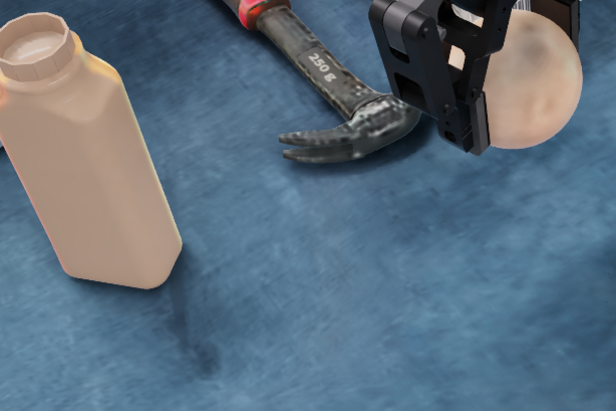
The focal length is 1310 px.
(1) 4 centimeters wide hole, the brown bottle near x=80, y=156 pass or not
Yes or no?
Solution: No
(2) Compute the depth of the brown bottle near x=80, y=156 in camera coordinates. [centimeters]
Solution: 61.2 centimeters
